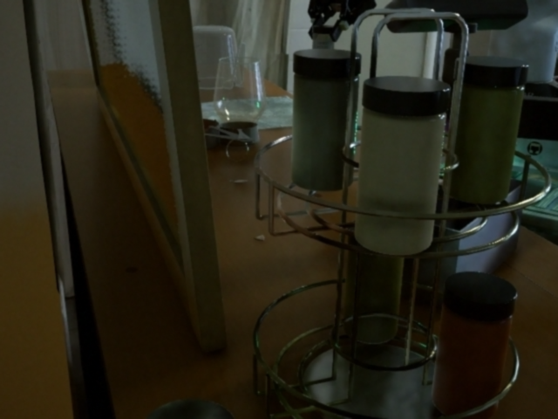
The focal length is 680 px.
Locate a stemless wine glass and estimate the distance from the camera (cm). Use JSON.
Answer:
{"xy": [241, 104], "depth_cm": 109.7}

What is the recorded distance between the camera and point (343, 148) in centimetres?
42.6

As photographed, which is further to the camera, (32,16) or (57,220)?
(57,220)

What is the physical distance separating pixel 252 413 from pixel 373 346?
117 mm

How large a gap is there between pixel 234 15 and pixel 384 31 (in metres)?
0.637

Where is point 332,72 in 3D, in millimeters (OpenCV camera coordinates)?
(33, -84, 416)

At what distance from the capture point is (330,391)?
0.468m

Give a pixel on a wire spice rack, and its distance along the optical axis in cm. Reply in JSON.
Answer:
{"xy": [396, 378], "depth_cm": 48.4}

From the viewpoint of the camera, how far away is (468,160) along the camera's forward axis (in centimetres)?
42.3

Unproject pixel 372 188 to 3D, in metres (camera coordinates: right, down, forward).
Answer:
(0.048, -0.011, 0.349)

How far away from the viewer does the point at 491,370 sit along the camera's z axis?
417 mm

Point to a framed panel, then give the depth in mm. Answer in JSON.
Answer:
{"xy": [154, 90], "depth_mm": 557}

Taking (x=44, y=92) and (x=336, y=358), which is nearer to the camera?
(x=336, y=358)

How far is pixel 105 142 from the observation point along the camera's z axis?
1.055 m

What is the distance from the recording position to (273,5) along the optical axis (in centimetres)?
225.8

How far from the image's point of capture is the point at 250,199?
2.736 ft

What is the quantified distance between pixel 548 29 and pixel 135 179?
2.328 ft

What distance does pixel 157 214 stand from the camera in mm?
665

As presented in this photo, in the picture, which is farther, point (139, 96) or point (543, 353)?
point (139, 96)

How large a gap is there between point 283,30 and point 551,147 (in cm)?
145.1
